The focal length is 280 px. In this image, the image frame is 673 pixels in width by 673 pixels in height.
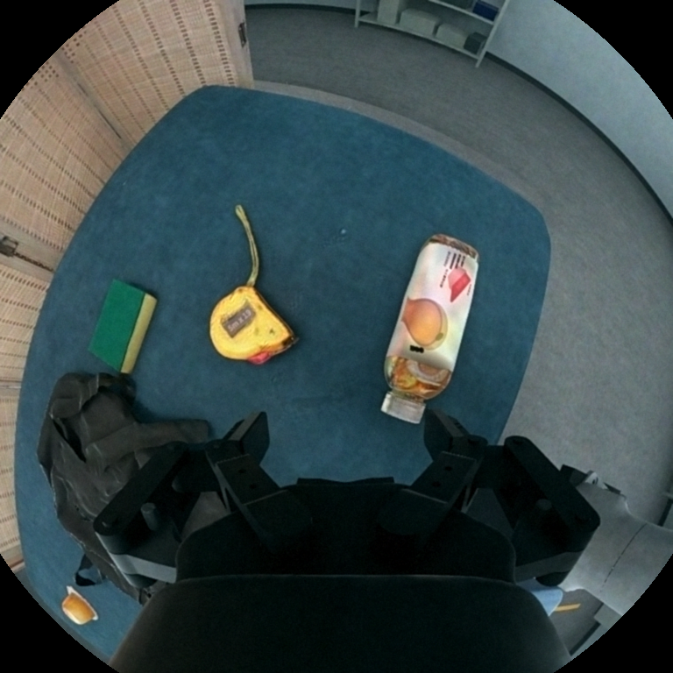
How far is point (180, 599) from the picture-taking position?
0.02m

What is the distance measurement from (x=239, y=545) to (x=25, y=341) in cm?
77.0

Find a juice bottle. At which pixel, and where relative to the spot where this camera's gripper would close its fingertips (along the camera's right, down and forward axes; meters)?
(434, 290), offset (0.082, -0.089, 0.087)

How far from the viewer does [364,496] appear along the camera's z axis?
0.229 feet

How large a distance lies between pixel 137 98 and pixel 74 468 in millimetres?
768

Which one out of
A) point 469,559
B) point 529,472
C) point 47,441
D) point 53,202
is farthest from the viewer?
point 53,202

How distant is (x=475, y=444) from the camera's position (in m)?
0.09

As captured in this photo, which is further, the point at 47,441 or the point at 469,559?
the point at 47,441

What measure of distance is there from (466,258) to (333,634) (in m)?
0.28

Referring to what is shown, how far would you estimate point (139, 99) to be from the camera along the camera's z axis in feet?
1.18

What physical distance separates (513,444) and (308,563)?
3.32 inches

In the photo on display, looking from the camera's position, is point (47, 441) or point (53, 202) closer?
point (47, 441)

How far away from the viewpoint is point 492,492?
379 mm

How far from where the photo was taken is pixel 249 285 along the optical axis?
0.27m

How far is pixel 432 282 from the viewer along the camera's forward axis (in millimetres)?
235

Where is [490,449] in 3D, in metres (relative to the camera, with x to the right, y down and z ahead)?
(0.062, 0.046, 0.093)

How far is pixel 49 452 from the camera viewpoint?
0.722ft

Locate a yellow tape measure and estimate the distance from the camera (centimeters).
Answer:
[258,329], 25.0 centimeters

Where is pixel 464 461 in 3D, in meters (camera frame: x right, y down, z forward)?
(0.040, 0.039, 0.073)
